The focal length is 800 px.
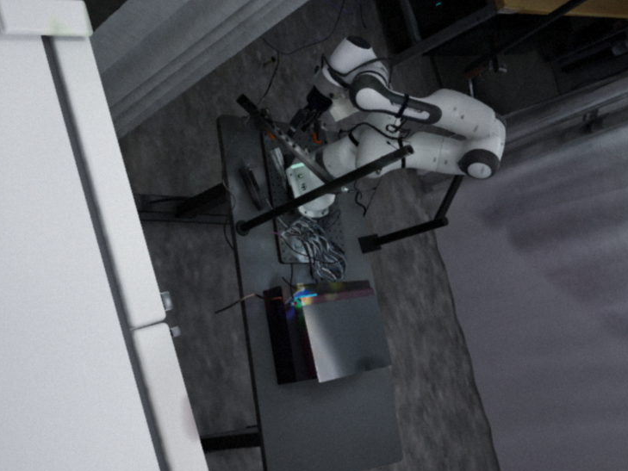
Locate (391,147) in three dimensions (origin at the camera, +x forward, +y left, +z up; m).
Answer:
(2.415, -0.231, 0.262)

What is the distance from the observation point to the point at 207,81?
3.662m

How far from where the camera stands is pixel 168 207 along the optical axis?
10.548 feet

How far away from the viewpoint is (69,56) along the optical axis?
4.029 feet

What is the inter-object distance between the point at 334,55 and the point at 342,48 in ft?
0.107

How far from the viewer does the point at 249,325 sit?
2.468 m

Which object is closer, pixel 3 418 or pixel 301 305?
pixel 3 418

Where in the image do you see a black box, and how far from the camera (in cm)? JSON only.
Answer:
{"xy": [288, 352], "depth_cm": 244.8}

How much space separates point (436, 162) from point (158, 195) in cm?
125.7

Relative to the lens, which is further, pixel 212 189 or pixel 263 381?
pixel 212 189

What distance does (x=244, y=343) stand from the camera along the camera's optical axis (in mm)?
3456

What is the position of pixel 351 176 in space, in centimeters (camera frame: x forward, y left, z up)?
(217.7, -10.2, 15.8)

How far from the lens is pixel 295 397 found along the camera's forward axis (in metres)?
2.521

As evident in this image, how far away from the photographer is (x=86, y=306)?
1147 millimetres

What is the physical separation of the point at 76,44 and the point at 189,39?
1178 mm

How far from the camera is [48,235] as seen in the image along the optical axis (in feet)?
3.726

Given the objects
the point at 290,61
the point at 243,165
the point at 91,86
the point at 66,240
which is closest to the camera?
the point at 66,240

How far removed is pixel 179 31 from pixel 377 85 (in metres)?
0.647
